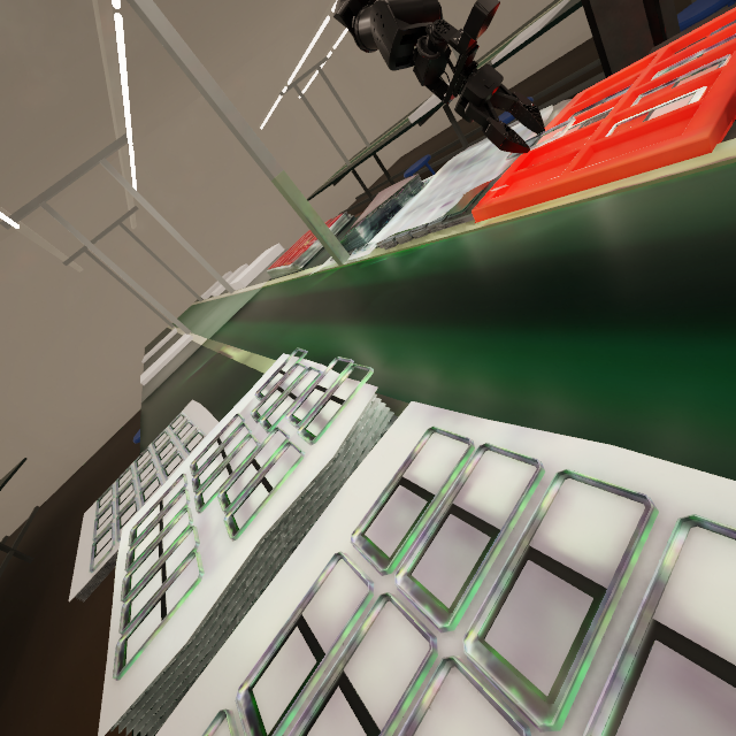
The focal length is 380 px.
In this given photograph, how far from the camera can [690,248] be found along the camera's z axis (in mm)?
384

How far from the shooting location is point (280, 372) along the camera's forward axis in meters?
0.73

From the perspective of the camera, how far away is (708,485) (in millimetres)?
195

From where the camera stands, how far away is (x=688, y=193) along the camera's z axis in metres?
0.45

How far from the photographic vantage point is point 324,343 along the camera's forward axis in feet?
2.83

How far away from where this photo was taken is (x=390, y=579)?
0.893ft

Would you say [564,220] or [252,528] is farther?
[564,220]

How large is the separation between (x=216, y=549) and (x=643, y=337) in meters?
0.50

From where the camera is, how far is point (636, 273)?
40.8cm

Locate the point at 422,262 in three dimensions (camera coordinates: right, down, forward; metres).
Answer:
(0.120, -0.232, 0.834)

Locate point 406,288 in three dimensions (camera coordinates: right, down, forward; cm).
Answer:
(8.0, -16.7, 78.9)

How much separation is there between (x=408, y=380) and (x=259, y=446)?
0.24 m

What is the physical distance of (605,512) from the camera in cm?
21.6

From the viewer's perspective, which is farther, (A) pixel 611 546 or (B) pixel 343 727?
(B) pixel 343 727

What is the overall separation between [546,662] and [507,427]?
0.15 metres

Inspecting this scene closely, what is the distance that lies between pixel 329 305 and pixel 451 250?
398mm

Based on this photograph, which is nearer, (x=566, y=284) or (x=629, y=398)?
(x=629, y=398)

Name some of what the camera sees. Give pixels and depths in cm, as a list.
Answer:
- grey metal post (147, 12): 93.8 cm
- white foam liner (467, 181): 94.3 cm
- red tray (590, 147): 63.8 cm
